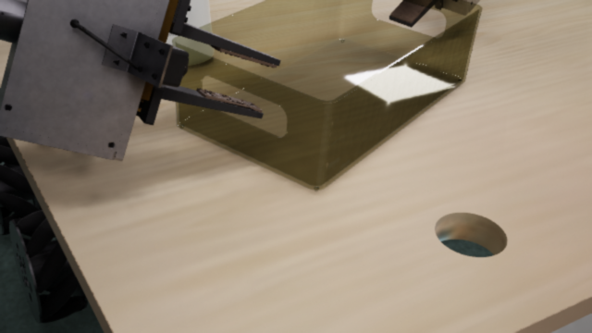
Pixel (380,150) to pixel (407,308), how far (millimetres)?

184

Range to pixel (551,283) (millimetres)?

481

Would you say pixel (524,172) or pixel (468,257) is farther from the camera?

pixel (524,172)

